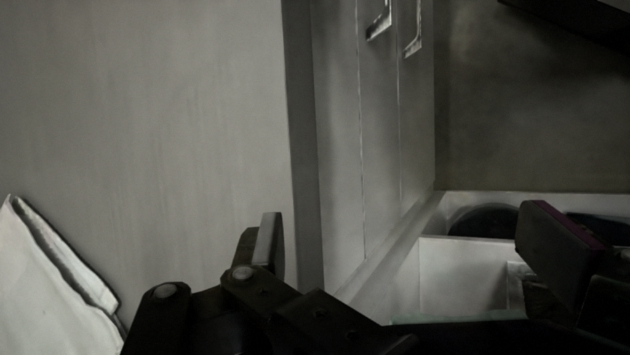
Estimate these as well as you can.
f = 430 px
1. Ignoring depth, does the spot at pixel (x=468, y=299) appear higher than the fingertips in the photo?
No
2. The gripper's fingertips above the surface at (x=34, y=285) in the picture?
Yes
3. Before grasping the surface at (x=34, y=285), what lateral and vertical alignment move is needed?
Left by 23.6 centimeters, down by 11.3 centimeters
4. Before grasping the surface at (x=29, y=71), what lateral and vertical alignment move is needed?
Left by 22.9 centimeters, up by 3.7 centimeters
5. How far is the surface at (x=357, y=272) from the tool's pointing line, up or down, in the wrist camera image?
Down by 17.8 centimeters
